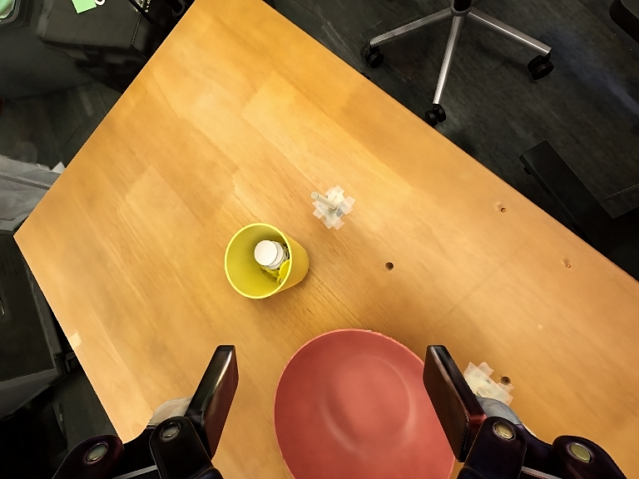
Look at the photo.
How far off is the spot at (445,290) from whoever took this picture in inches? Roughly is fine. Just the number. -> 13
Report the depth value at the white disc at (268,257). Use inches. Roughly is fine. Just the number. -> 14
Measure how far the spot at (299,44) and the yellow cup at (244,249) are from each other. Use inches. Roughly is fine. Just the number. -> 12
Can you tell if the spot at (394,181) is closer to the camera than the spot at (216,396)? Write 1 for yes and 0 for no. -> 0
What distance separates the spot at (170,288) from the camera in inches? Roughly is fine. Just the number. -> 17
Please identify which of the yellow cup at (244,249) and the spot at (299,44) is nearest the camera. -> yellow cup at (244,249)
